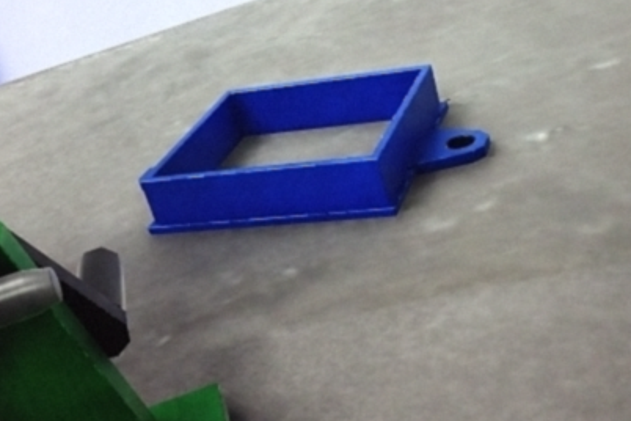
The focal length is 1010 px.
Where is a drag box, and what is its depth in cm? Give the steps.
Position in the image: (299, 189)
Edges: (142, 175), (481, 131)
Apparent size = √((481 - 142)² + (175 - 131)²) = 342 px
Actual size ≈ 15.6 cm
Distance = focal length × actual size / apparent size = 1010 × 15.6 / 342 = 46.1 cm
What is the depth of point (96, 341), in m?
0.30
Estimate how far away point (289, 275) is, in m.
0.40
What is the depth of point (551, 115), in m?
0.47
